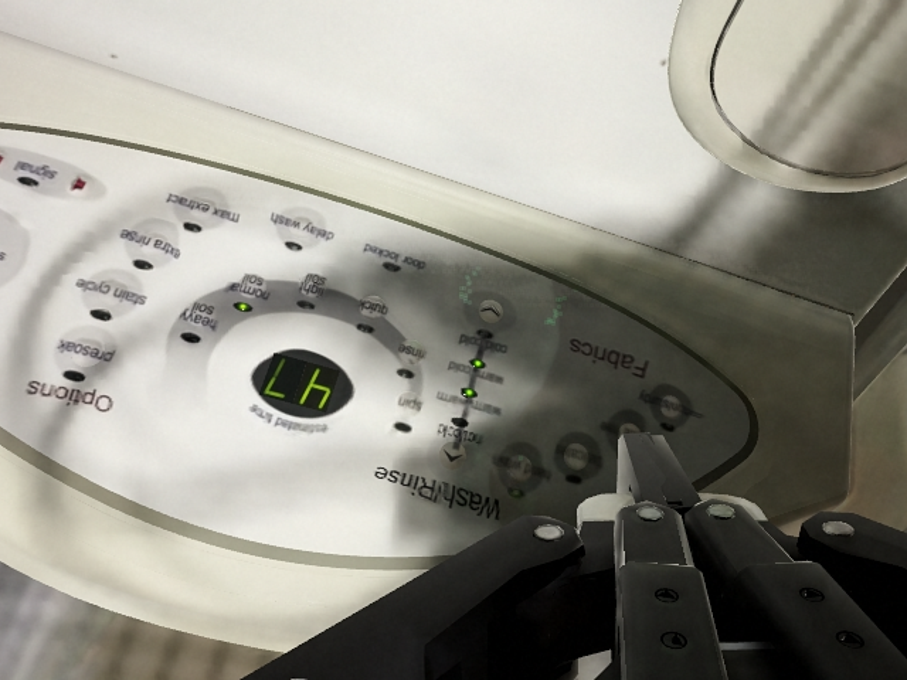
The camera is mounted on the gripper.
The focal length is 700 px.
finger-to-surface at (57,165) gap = 9 inches.
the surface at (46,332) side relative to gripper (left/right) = Left.
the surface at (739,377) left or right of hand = Right.
